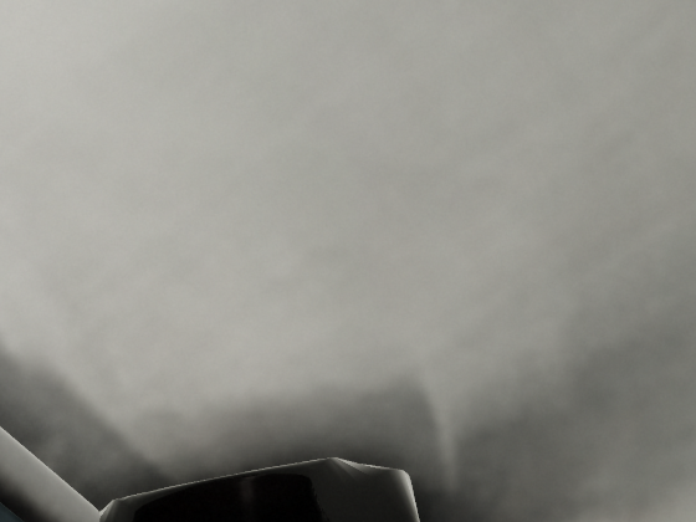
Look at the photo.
lens-to-surface at <219, 122> distance ... 12.9 cm.
real distance the surface at <87, 124> to the surface at <549, 66> ... 5.8 cm.
range to the surface at <223, 187> ... 13.3 cm.
measured depth of the surface at <542, 275> ... 14.4 cm.
line length the surface at <231, 148> to the surface at <223, 187> ... 0.5 cm.
camera-to-surface at <549, 66> distance ... 13.1 cm.
measured depth of the surface at <231, 148> ... 13.1 cm.
